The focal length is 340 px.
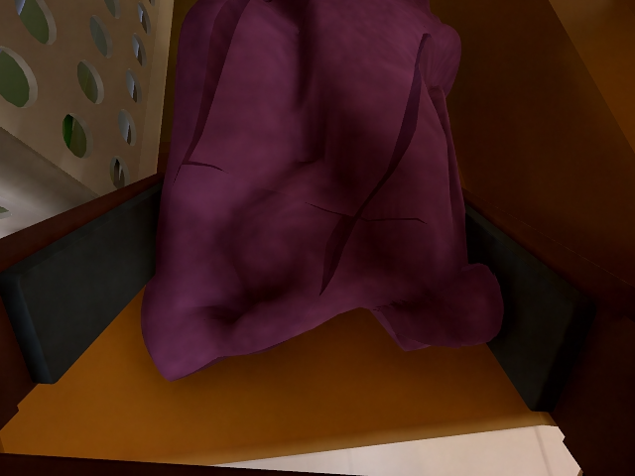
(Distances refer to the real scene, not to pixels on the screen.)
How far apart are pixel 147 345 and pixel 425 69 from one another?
0.337 feet

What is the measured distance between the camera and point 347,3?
0.244 ft

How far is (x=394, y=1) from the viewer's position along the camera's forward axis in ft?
0.264

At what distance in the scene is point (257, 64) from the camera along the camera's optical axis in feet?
0.237

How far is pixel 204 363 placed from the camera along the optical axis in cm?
9.1

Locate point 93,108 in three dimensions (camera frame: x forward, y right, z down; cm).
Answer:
(8.4, -5.6, -3.2)

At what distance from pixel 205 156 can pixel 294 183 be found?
2.0cm

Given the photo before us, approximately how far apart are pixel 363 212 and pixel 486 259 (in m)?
0.026

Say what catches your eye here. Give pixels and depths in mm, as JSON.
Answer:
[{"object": "purple cloth", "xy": [262, 125], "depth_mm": 73}]

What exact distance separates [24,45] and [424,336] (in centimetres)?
9.4

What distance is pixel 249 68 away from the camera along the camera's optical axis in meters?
0.072

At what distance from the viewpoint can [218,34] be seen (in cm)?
7.6

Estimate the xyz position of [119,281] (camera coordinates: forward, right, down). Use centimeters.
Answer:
(6.9, -4.0, 0.9)

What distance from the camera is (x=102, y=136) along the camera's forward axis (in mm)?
86

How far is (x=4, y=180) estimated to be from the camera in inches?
2.37
